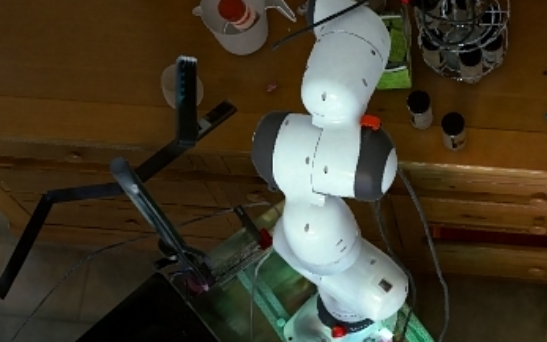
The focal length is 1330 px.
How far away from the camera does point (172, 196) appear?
3130mm

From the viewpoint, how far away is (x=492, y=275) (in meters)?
3.233

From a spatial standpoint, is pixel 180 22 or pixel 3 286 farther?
pixel 180 22

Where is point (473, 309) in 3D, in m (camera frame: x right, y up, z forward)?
(0.510, -0.354, 3.374)

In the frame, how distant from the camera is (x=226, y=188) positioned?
3.037 m

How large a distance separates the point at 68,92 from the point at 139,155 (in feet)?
0.710

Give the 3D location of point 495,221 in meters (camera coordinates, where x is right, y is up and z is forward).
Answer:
(0.502, -0.114, 2.993)

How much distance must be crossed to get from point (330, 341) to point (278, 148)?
0.627 m

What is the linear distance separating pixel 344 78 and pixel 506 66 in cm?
81.4

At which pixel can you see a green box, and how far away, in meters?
[398, 74], 2.592 meters

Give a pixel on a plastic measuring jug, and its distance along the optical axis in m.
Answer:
(238,44), 2.680 m

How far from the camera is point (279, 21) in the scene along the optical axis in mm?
2755

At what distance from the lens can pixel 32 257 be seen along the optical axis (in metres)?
3.634

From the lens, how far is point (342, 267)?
2.099 metres

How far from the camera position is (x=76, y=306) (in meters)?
3.562

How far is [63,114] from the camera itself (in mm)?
2762

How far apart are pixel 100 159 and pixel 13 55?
0.299m
